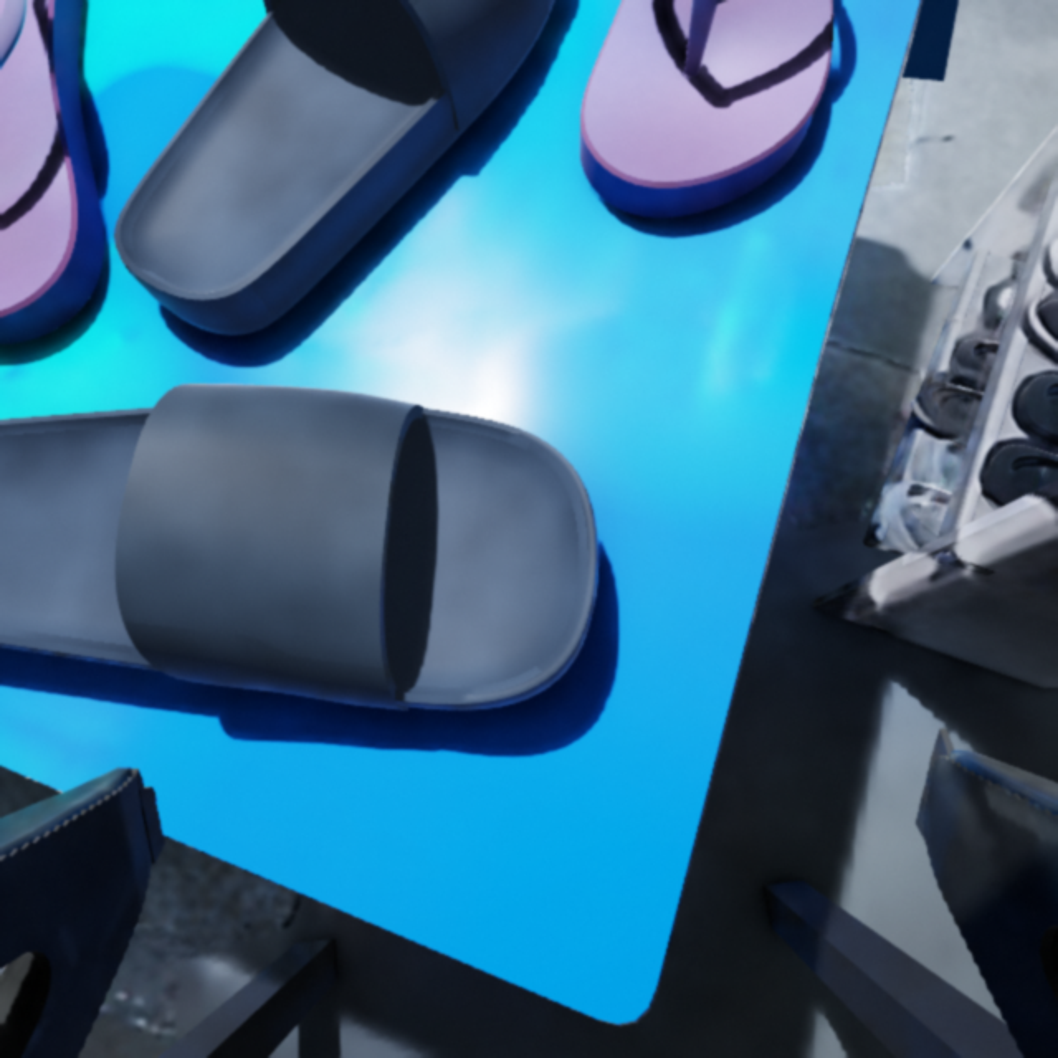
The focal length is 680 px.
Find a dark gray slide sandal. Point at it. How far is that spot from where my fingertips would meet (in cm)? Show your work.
Where the fingertips would meet: pixel (544, 802), depth ≈ 8.2 cm
Dark gray slide sandal: pixel (303, 554), depth ≈ 18.4 cm
Ahead = object depth - fingertip depth = 18.4 - 8.2 = 10.2 cm
Right of the fingertips ≈ -6.3 cm
Down from the fingertips ≈ -2.6 cm
Total distance = √(ahead² + right² + down²) = √(10.2² + (-6.3)² + (-2.6)²) = 12.3 cm
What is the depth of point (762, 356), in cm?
25.1
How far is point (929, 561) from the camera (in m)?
0.68
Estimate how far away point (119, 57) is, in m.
0.31
